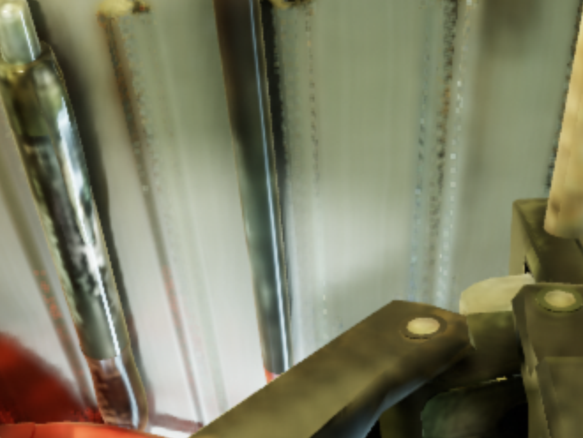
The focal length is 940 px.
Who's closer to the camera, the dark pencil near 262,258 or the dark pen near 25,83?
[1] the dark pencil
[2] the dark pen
2
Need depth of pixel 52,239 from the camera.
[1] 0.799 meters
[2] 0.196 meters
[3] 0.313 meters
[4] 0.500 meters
2
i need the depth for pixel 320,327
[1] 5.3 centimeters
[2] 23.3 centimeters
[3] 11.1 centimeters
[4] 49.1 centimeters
2
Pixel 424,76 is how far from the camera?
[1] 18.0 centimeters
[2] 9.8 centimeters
1
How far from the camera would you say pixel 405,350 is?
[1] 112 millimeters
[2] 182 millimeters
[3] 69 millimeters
1
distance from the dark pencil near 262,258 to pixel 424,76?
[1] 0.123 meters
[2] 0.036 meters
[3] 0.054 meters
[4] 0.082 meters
3
